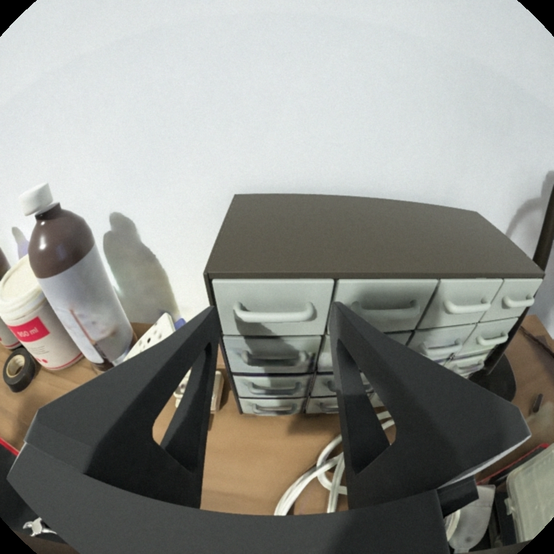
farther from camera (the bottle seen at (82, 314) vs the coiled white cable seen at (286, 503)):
The bottle.
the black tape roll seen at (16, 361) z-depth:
0.192 m.
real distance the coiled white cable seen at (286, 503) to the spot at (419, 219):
0.217 m.
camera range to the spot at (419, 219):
0.152 m.
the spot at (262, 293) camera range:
0.109 m.
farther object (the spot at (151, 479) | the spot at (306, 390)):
The spot at (306, 390).
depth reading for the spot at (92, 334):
0.182 m.
